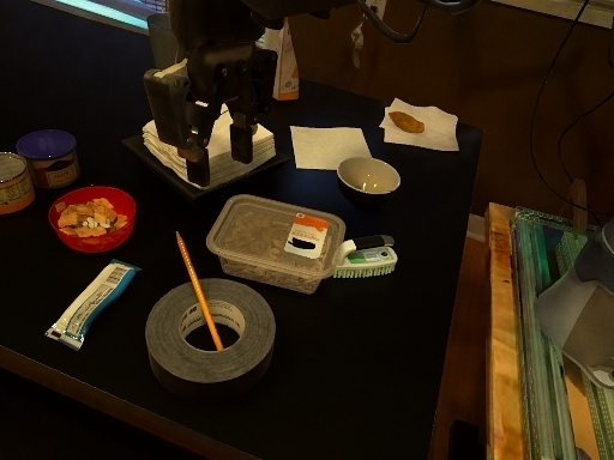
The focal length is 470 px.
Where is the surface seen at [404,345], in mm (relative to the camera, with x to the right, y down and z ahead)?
(135, 160, 651)

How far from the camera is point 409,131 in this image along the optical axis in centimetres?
109.7

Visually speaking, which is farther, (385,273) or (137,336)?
(385,273)

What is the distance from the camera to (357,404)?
57.6 centimetres

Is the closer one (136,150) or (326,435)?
(326,435)

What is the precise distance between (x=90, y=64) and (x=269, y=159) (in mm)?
605

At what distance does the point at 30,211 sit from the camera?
2.468ft

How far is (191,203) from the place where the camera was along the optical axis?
810mm

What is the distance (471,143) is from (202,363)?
854 millimetres

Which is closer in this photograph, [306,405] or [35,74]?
[306,405]

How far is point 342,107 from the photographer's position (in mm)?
1172

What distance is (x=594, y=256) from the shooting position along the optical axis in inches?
21.05

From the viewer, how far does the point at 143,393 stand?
0.55 metres

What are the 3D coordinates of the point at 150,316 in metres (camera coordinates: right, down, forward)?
(-0.191, 0.106, 0.574)

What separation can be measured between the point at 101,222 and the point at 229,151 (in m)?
0.23

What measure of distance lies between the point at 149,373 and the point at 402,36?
1.591ft

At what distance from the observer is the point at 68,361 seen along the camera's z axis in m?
0.57
